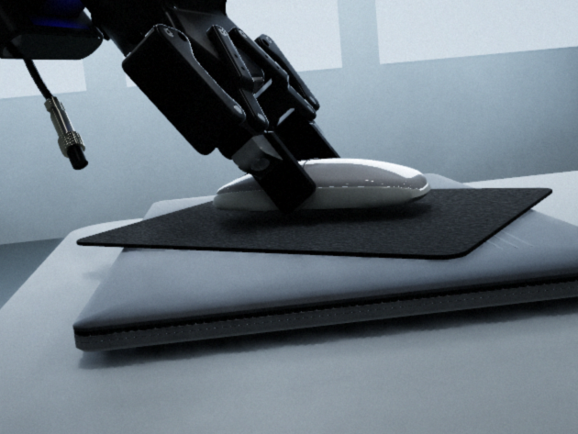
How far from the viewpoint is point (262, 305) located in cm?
25.8

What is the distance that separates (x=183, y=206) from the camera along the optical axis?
19.56 inches

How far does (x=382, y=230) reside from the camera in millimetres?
346

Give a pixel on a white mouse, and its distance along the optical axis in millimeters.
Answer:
(413, 185), 372 millimeters

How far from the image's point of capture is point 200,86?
34.7cm

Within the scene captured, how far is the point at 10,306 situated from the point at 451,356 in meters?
0.212

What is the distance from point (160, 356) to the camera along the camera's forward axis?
262 mm

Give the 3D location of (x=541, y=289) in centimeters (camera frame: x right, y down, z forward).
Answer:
(8.8, 2.5, 26.4)

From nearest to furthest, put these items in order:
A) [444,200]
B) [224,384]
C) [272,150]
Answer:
[224,384] → [272,150] → [444,200]

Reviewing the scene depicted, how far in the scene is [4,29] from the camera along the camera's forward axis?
0.404 m

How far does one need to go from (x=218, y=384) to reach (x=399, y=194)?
16.7 centimetres

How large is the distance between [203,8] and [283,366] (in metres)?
0.239

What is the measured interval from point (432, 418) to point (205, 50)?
242 mm

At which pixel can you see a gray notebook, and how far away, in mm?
[530,262], 275 mm

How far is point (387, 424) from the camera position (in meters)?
0.194

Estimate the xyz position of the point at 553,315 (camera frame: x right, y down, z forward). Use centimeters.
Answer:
(9.3, 3.4, 26.7)

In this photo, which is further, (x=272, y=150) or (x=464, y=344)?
(x=272, y=150)

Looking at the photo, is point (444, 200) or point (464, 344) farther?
point (444, 200)

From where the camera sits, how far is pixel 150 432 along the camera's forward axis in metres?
0.202
